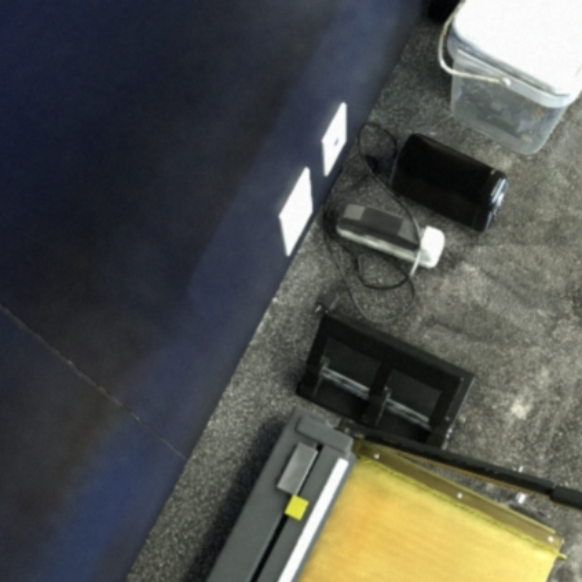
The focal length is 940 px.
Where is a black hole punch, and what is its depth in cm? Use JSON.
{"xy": [354, 354], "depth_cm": 141.5}
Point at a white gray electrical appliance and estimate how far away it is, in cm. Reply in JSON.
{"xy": [373, 230], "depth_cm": 141.9}
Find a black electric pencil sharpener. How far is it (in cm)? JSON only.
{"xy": [417, 168], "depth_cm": 141.3}
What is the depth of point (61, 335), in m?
0.761
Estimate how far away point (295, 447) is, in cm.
132.7
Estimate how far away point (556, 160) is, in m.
1.532
